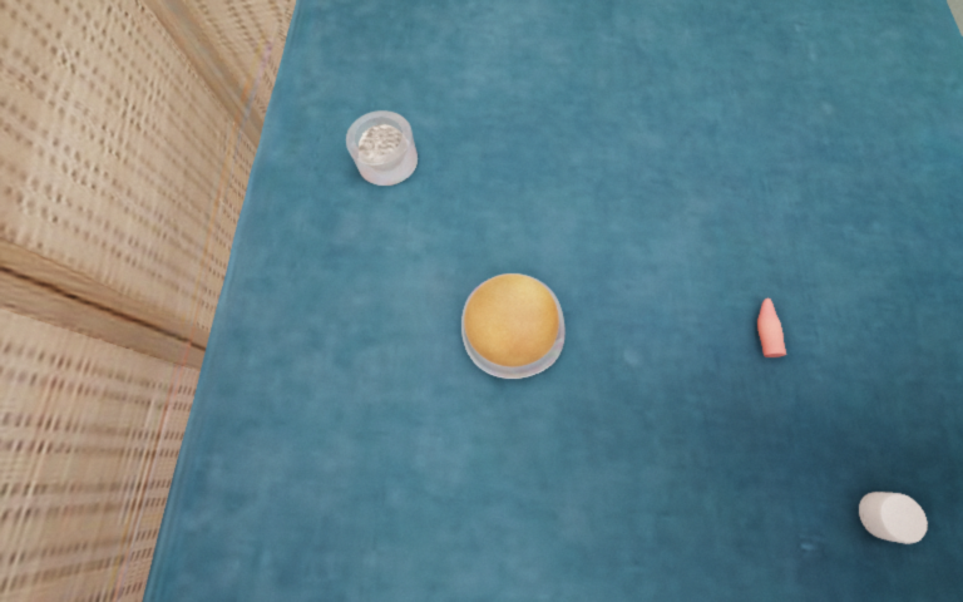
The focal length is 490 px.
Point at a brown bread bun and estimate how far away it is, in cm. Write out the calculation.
Pixel: (522, 320)
Edge pixels: (463, 321), (558, 321)
Size in pixels = 558 - 463 = 95 px
True size ~ 7.4 cm
Distance = focal length * true size / size in pixels = 490 * 7.4 / 95 = 38.2 cm
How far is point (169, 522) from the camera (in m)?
0.372
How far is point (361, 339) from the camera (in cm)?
41.5
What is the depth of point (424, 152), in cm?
47.7
